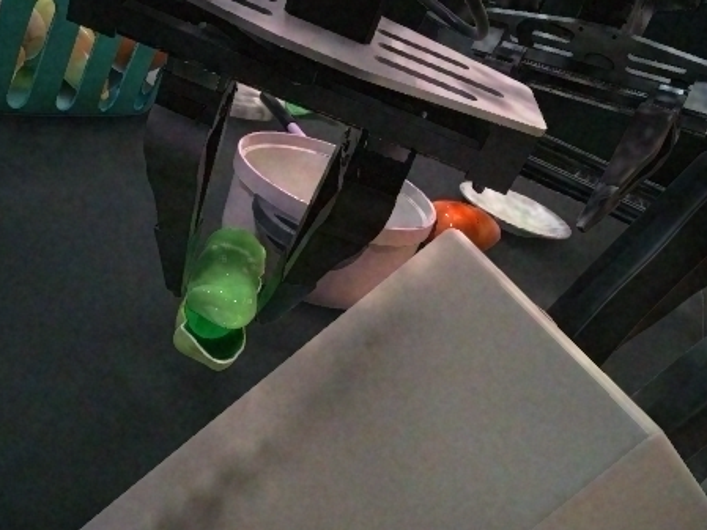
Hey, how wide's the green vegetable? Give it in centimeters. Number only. 2.6
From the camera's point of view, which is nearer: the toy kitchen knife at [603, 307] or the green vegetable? toy kitchen knife
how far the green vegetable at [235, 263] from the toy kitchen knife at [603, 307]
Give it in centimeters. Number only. 15.3
